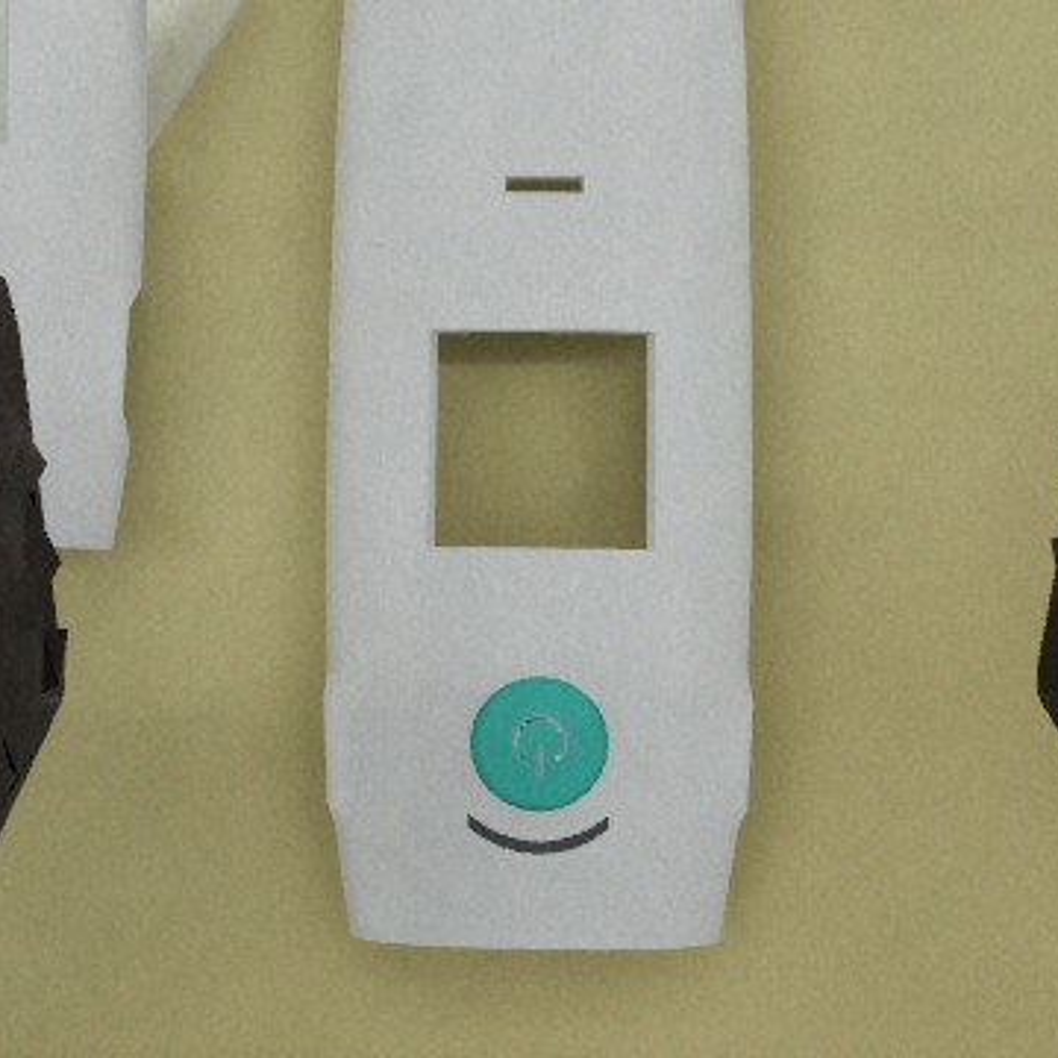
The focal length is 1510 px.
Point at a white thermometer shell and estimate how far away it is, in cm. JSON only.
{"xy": [551, 700], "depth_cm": 13.2}
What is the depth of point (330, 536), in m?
0.14
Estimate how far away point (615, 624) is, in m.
0.13
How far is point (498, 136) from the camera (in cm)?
13.6
